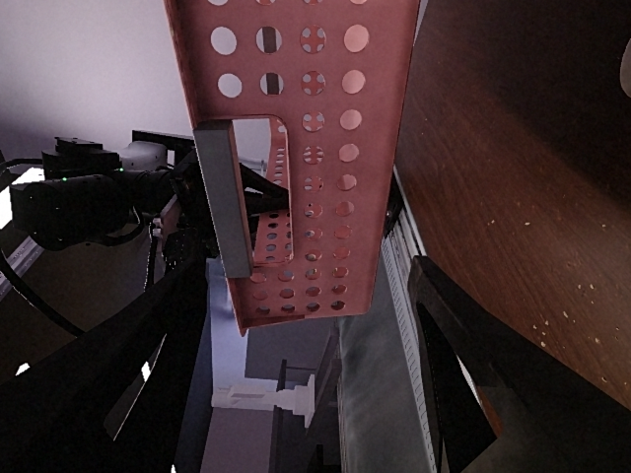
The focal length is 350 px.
Q1. Tell me how far it is between the spot at 23,112 and the pink plastic basket at 373,99. Round it. Tell me briefly.
A1. Roughly 103 cm in a straight line.

Q2. Check whether the spot at 540,465 lies at a greater depth than the pink plastic basket at 373,99.
A2. no

Q3. Relative to the camera, is the spot at 23,112 farther off than the spot at 525,464?
A3. yes

Q4. How far away does the spot at 96,235 sit from the point where this was shot? Round it. Tell me briefly.
A4. It's about 30 cm away.

Q5. What's the distance from my viewpoint to the spot at 51,236? Round it. Tell me briefly.
A5. It's about 29 cm away.

Q6. What distance separates the spot at 486,387 from the camera? Round it. Tell me briefly.
A6. I'd say 7 cm.

